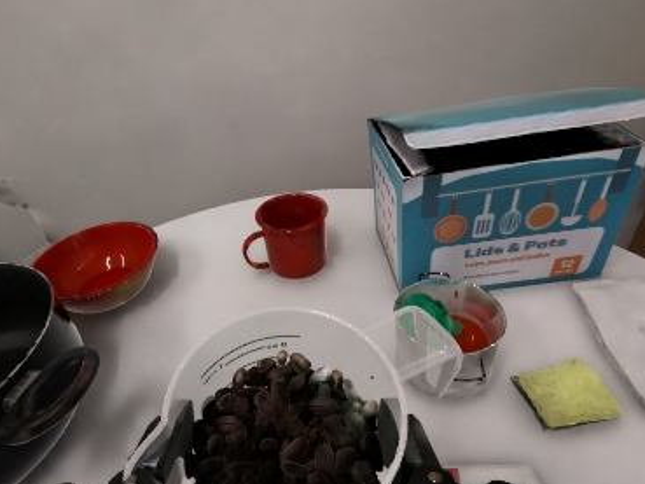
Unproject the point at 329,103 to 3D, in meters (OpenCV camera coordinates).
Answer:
(0.011, -0.275, 0.829)

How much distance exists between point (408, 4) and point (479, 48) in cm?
16.1

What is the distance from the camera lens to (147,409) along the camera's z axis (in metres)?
0.38

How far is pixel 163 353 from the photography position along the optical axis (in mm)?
439

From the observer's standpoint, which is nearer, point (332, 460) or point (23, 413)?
point (332, 460)

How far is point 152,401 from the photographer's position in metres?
0.39

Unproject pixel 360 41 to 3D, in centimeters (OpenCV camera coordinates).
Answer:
(6.7, -36.8, 76.8)

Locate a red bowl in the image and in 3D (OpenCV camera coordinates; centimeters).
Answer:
[90,278], at (-32.6, 5.1, 55.2)

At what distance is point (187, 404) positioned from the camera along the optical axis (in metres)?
0.15

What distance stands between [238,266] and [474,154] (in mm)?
322

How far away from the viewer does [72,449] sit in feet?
1.16

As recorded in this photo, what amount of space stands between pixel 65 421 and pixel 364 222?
0.44 metres

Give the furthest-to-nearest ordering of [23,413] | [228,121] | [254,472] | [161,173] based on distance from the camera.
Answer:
[161,173] > [228,121] > [23,413] > [254,472]

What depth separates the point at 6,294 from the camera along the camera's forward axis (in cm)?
44.1

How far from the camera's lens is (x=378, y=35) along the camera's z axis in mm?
766

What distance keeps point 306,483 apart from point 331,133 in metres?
0.79

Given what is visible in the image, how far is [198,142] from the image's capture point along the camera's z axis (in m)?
0.85

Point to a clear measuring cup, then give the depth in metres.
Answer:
[394, 341], 0.157 metres

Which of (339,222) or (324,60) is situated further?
(324,60)

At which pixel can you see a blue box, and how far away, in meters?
(556, 154), 0.393 meters
